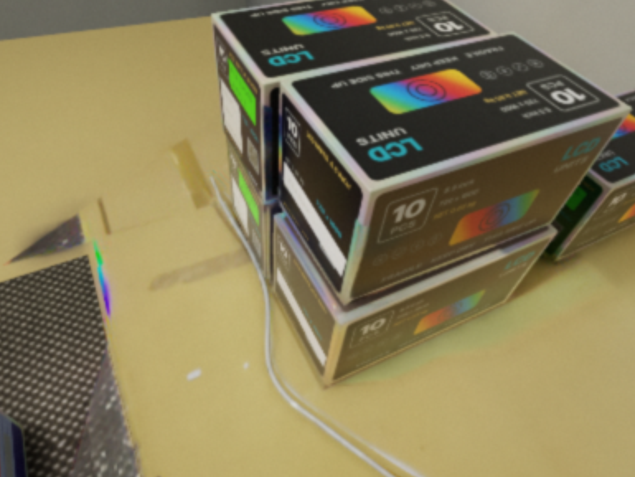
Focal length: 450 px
> Which of the product box at pixel x=393, y=322 or the black box at pixel x=507, y=154 is the shorter distance from the camera?
the black box
> Measure the product box at pixel x=393, y=322 to the black box at pixel x=507, y=154, straight line.
about 13.0 cm
> Would a 25 cm slot accommodate the black box at pixel x=507, y=154 widthwise? Answer yes or no.
yes
> What length does the black box at pixel x=507, y=154 have?
about 19.9 cm
